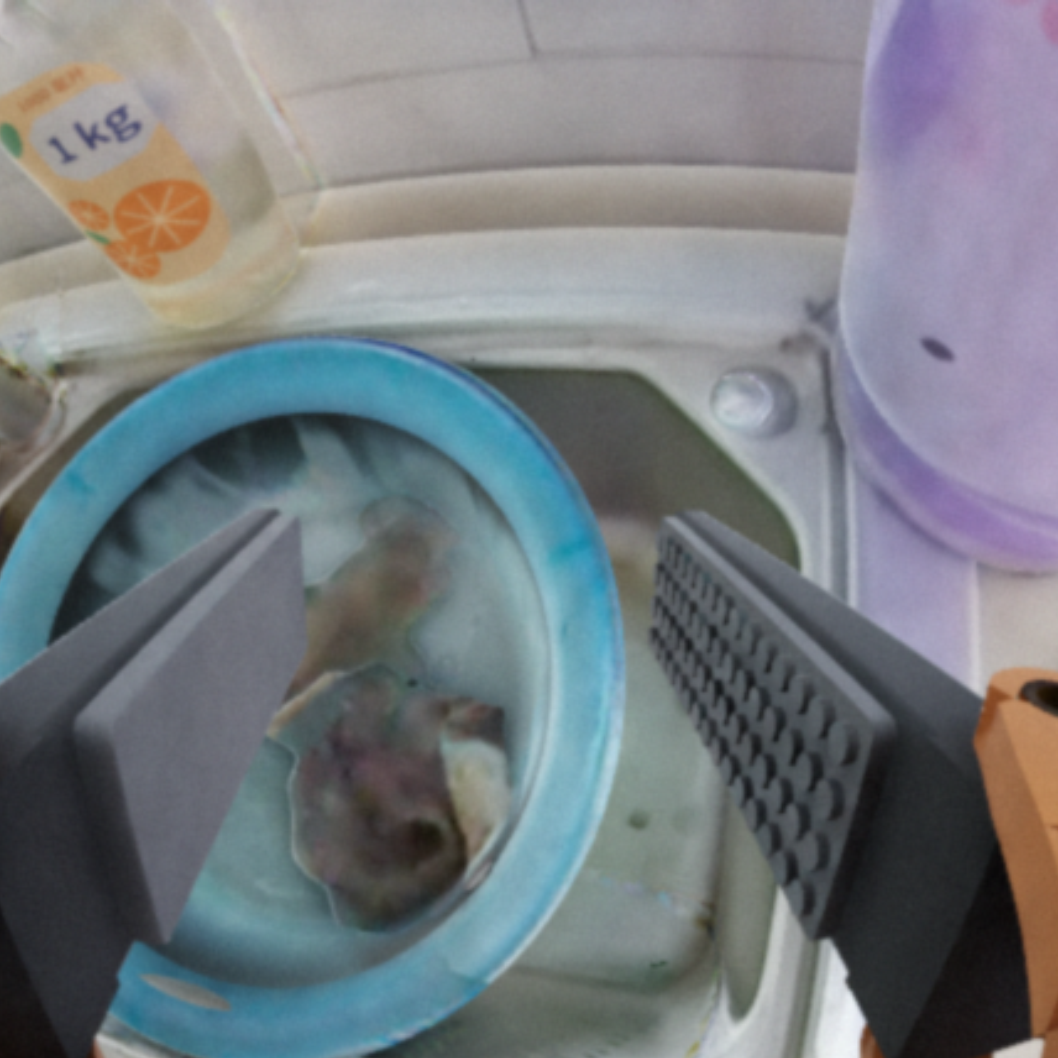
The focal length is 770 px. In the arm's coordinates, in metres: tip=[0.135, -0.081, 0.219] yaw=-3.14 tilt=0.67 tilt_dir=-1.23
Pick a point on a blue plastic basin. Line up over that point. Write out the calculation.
Blue plastic basin: pixel (517, 624)
Spot straight below the gripper: (588, 719)
Gap right in the picture ≈ -0.041 m
Gap up in the picture ≈ 0.059 m
Picture right, in the arm's axes = (cos(yaw), sin(yaw)) = (cos(-3.14), sin(-3.14)) = (-1.000, -0.002)
Picture up, in the arm's axes = (-sin(yaw), cos(yaw)) = (0.002, -1.000)
Move = gap right × picture right + gap up × picture up = -0.041 × (-1.000, -0.002) + 0.059 × (0.002, -1.000) = (0.041, -0.059) m
Target = tip + move = (0.135, -0.081) + (0.041, -0.059) = (0.176, -0.140) m
Distance to move = √(0.041² + (-0.059)²) = 0.072 m
Lined up to begin with (within 0.02 m)? 0.072 ≥ 0.02, so no
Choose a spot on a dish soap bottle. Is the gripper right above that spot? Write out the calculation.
Dish soap bottle: pixel (149, 124)
Spot straight below the gripper: (588, 719)
Gap right in the picture ≈ -0.144 m
Gap up in the picture ≈ 0.215 m
Picture right, in the arm's axes = (cos(yaw), sin(yaw)) = (cos(-3.14), sin(-3.14)) = (-1.000, -0.002)
Picture up, in the arm's axes = (-sin(yaw), cos(yaw)) = (0.002, -1.000)
Move = gap right × picture right + gap up × picture up = -0.144 × (-1.000, -0.002) + 0.215 × (0.002, -1.000) = (0.144, -0.215) m
Target = tip + move = (0.135, -0.081) + (0.144, -0.215) = (0.279, -0.296) m
Distance to move = √(0.144² + (-0.215)²) = 0.259 m
Lined up (within 0.02 m)? 0.259 ≥ 0.02, so no
